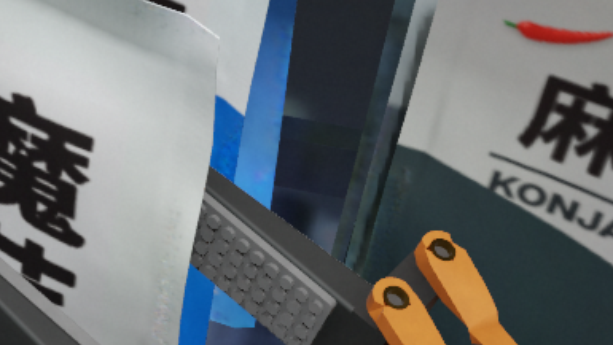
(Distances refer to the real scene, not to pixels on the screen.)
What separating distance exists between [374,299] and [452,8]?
7.3 cm

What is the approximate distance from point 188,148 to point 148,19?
2.7cm

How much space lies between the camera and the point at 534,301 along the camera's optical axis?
398 mm

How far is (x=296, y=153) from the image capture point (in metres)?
0.69

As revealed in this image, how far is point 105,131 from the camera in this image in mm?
306

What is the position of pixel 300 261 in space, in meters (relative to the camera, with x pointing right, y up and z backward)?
(-0.001, -0.019, -0.330)

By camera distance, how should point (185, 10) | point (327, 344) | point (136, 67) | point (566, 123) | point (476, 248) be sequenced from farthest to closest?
point (185, 10) > point (476, 248) > point (566, 123) > point (327, 344) > point (136, 67)

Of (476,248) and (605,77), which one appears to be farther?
(476,248)

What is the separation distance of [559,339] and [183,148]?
0.14 meters

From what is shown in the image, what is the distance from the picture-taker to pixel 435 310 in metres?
0.41

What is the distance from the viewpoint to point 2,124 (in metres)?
0.31

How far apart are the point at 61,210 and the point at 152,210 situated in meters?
0.02

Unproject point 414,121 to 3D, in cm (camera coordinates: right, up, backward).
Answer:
(2.6, 1.2, -38.1)

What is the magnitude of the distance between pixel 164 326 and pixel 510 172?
9.7cm

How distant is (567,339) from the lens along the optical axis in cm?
39.9

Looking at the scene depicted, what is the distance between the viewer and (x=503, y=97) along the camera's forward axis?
0.37 m

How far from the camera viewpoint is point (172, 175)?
0.31 meters

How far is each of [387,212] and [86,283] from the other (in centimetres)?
9.9

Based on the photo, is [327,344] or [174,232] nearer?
[174,232]

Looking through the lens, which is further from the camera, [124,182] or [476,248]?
[476,248]

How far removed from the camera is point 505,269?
39.6cm

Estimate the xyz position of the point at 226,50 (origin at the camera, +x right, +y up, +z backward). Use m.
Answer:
(-0.022, 0.034, -0.431)

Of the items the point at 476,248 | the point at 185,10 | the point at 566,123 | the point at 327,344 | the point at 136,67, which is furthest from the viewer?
the point at 185,10
